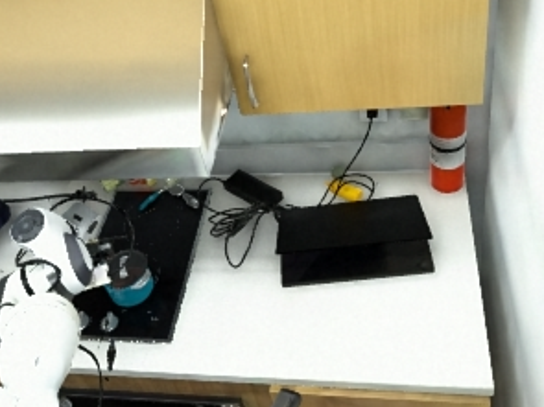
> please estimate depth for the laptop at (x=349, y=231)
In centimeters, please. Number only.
155
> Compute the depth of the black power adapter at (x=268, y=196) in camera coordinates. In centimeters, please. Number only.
175
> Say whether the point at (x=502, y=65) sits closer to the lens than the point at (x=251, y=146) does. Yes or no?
Yes
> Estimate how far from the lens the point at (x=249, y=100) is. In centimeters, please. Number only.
122
